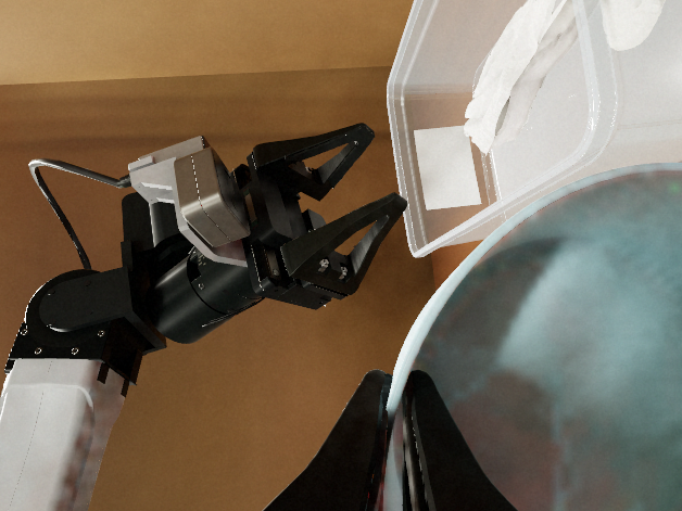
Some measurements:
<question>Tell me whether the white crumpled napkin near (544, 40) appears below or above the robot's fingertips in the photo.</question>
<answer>In the photo, the white crumpled napkin near (544, 40) is above the robot's fingertips.</answer>
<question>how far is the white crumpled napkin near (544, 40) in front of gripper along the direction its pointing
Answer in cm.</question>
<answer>I'd say 27.2 centimeters.</answer>
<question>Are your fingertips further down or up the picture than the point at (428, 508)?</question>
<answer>In the picture, the fingertips appear further up.</answer>
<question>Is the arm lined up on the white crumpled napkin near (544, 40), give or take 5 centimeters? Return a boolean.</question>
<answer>false</answer>
